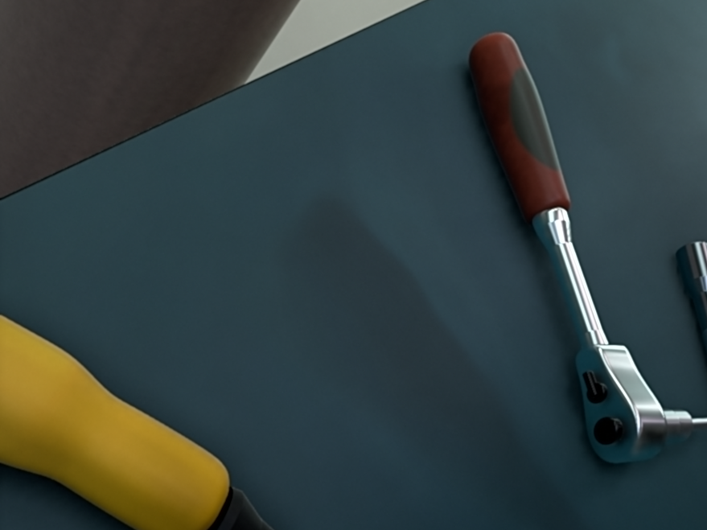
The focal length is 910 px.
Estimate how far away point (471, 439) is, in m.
0.320
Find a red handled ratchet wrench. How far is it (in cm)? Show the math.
Location: (519, 125)
Edge pixels: (478, 105), (663, 447)
Size in the image = √((663 − 478)² + (447 − 105)²) = 389 px
Actual size ≈ 16.9 cm
Distance from the camera = focal length × actual size / size in the image = 910 × 16.9 / 389 = 39.5 cm
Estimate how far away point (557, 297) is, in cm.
38.4
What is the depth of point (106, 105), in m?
0.495
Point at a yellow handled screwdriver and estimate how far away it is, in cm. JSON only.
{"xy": [73, 447], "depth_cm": 21.8}
